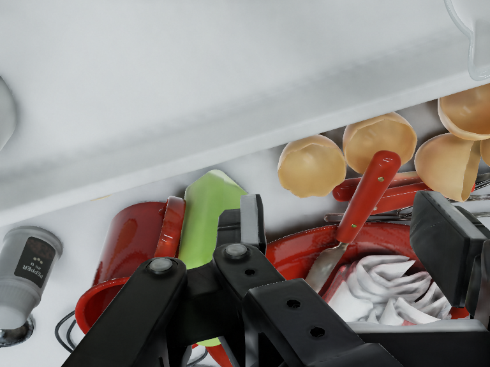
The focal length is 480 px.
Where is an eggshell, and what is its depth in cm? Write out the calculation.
Pixel: (302, 157)
Edges: (278, 177), (345, 158)
Apparent span = sqrt((345 - 278)^2 + (177 - 158)^2) = 70 px
Physical span ≈ 4.5 cm
Depth = focal length * physical span / apparent span = 480 * 4.5 / 70 = 30.9 cm
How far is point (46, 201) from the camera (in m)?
0.318
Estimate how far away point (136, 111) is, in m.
0.306
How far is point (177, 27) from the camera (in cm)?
27.2
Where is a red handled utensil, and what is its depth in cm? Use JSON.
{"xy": [383, 161], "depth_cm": 28.1}
